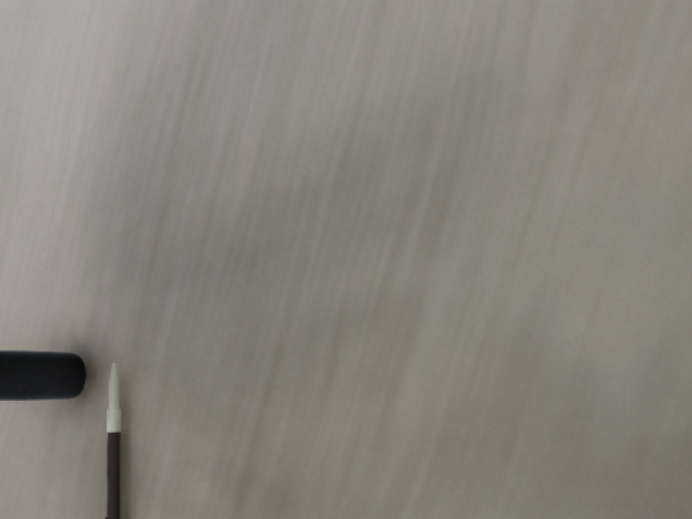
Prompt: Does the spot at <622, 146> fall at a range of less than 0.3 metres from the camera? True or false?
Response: True

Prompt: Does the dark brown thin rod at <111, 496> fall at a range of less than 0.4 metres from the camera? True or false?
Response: True

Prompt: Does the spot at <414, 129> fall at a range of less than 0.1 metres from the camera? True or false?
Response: False

